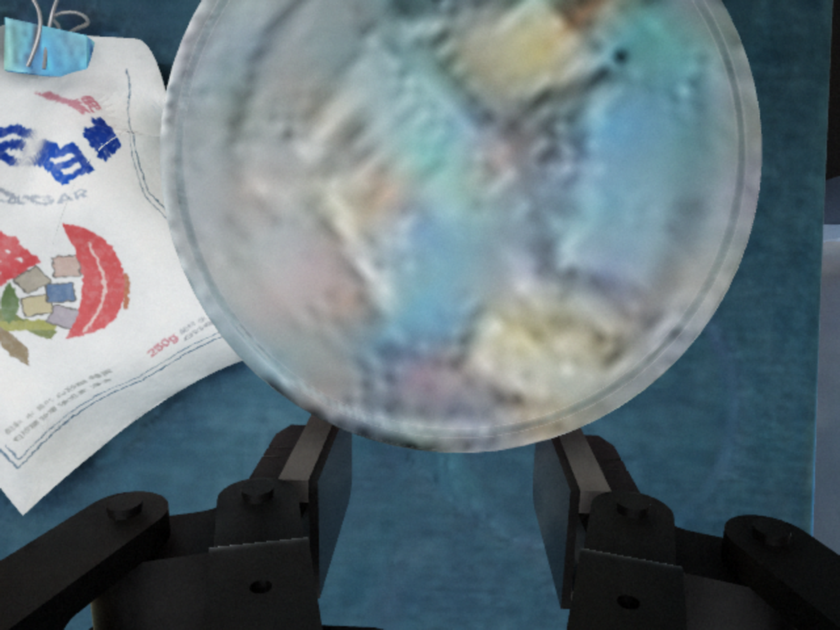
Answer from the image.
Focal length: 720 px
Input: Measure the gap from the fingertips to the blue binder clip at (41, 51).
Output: 22.6 centimeters.
